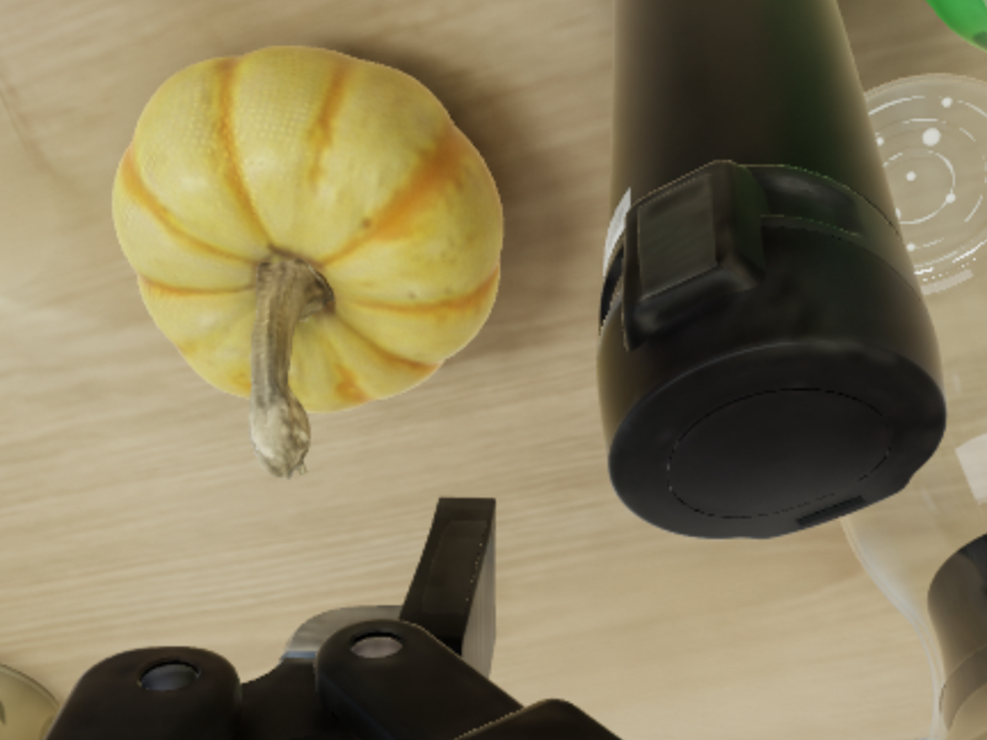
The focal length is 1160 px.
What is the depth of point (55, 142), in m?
0.409
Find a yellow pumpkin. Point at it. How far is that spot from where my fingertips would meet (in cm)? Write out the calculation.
Where the fingertips would meet: at (803, 531), depth ≈ 16.9 cm
Yellow pumpkin: at (368, 234), depth ≈ 35.5 cm
Ahead = object depth − fingertip depth = 35.5 − 16.9 = 18.6 cm
Right of the fingertips ≈ -10.0 cm
Down from the fingertips ≈ -8.8 cm
Straight-line distance = √(ahead² + right² + down²) = √(18.6² + (-10.0)² + (-8.8)²) = 22.9 cm
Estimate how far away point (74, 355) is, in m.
0.476
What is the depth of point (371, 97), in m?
0.348
